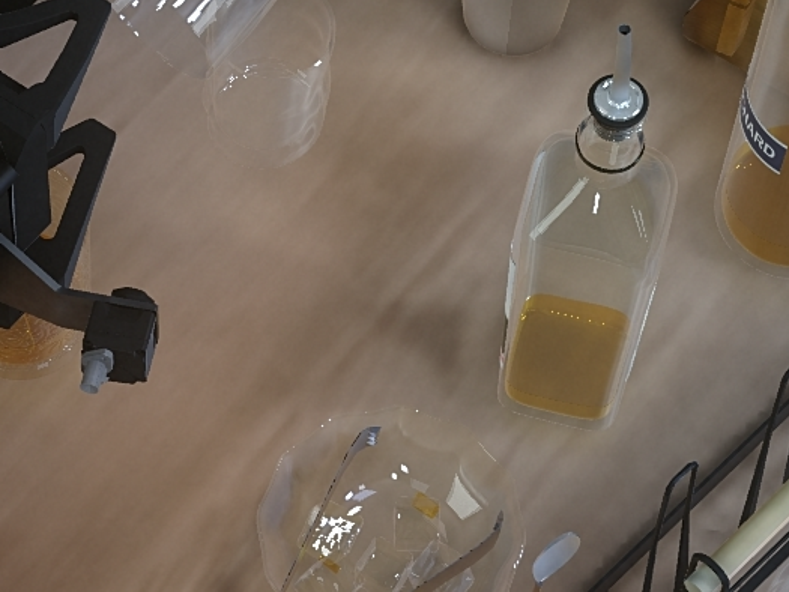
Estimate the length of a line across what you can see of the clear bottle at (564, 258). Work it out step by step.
Real size ≈ 6.9 cm
Endpoints: (510, 245), (656, 282)
Apparent size = sqrt((656 - 510)^2 + (282 - 245)^2) = 151 px
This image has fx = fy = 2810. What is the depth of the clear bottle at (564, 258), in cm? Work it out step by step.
Distance from the camera = focal length * real size / apparent size = 2810 * 6.9 / 151 = 128.4 cm
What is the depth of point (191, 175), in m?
1.49
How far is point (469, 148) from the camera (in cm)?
151.2
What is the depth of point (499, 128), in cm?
152.0
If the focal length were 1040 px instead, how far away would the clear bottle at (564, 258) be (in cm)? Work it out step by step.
Distance from the camera = focal length * real size / apparent size = 1040 * 6.9 / 151 = 47.5 cm
